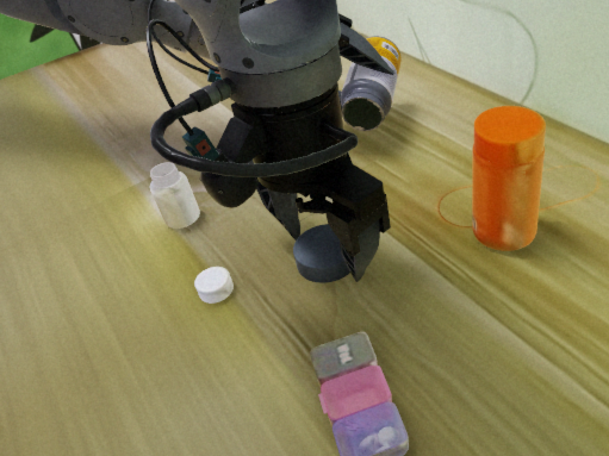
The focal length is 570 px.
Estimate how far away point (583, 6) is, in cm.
50.6
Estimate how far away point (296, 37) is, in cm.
32.8
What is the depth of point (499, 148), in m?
0.397
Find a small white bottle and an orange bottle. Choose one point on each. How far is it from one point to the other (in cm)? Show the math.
Small white bottle: pixel (168, 186), depth ≈ 49.6 cm
Orange bottle: pixel (504, 228), depth ≈ 44.1 cm
Offset in the image plane ≈ 28.3 cm
Depth offset = 49.6 - 44.1 = 5.5 cm
Distance = √(offset in the image plane² + depth offset²) = √(28.3² + 5.5²) = 28.8 cm
